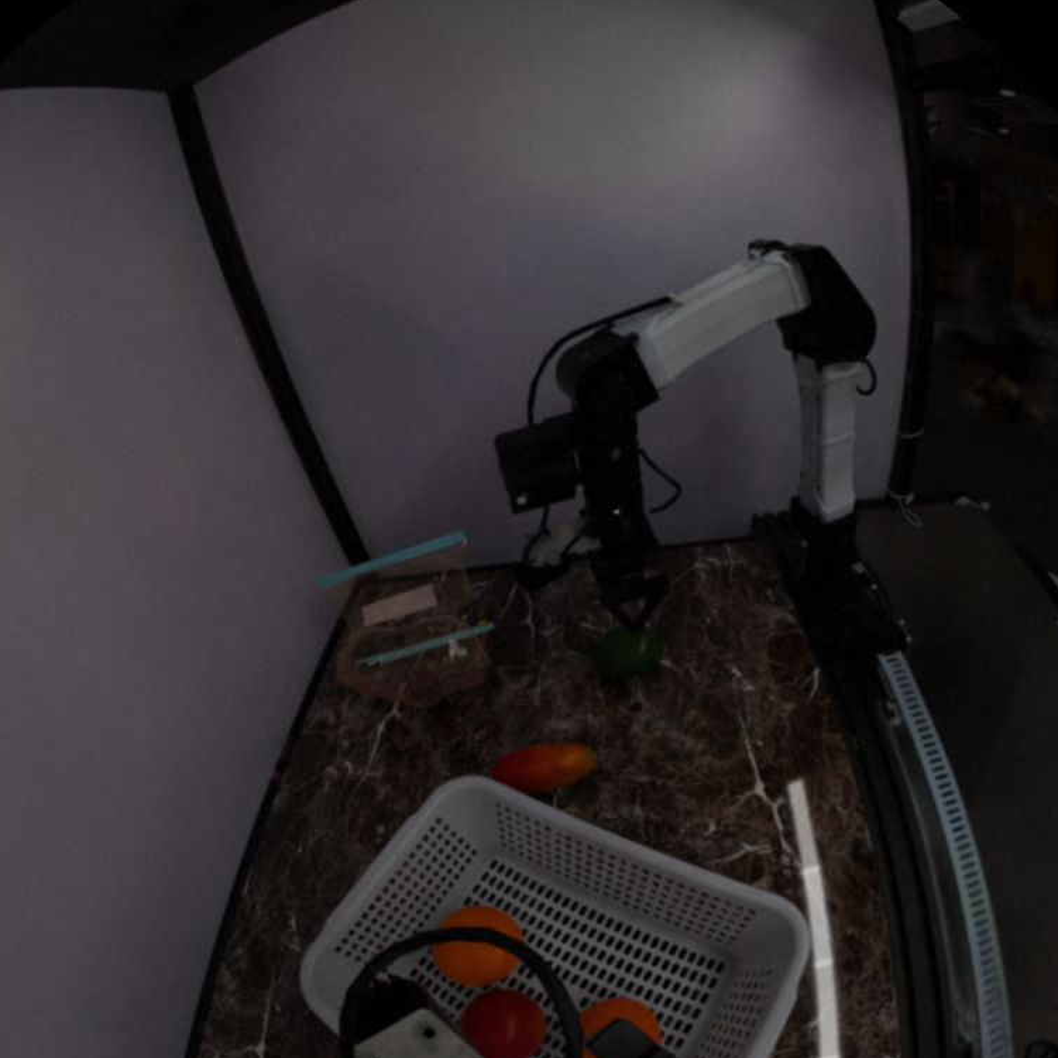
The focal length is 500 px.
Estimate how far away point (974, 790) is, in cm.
34.1
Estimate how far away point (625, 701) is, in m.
0.58
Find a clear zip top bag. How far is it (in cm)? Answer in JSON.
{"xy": [373, 666], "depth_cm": 55.9}
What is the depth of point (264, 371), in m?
0.67
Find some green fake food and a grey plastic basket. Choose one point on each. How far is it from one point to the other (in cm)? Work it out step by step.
Green fake food: at (642, 645), depth: about 56.4 cm
Grey plastic basket: at (786, 931), depth: about 26.5 cm
Offset in the image plane: about 19.1 cm
Depth offset = 56.4 - 26.5 = 29.9 cm
Distance = sqrt(offset in the image plane^2 + depth offset^2) = sqrt(19.1^2 + 29.9^2) = 35.5 cm
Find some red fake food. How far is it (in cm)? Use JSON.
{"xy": [497, 1020], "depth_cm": 27.8}
